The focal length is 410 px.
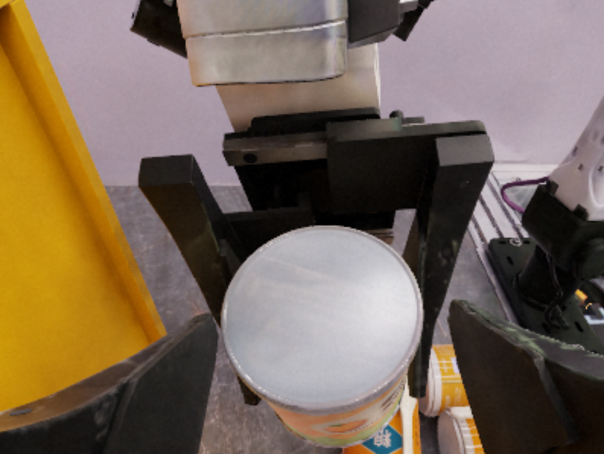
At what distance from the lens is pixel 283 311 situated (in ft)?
0.500

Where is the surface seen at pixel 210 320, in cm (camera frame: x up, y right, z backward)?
(-3.4, -3.1, -14.3)

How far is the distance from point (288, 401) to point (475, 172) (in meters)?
0.105

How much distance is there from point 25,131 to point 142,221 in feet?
1.393

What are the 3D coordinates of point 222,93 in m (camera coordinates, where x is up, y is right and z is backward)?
(0.046, -0.027, -0.157)

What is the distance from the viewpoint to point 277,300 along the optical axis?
0.511ft

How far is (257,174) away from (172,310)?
13.58 inches

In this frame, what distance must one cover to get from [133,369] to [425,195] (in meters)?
0.125

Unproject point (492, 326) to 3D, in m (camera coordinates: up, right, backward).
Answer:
(-0.029, 0.054, -0.107)

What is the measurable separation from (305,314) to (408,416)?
0.223 m

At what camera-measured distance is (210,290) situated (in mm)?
182

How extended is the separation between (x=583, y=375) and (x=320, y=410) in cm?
8.3

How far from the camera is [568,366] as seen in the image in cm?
7.6

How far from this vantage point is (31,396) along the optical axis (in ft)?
0.649

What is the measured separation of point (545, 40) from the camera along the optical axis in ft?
2.025

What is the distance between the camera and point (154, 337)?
343mm

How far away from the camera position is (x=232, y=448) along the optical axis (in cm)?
36.3

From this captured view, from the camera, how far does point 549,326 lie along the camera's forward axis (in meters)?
0.436

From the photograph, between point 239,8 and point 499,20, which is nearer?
point 239,8
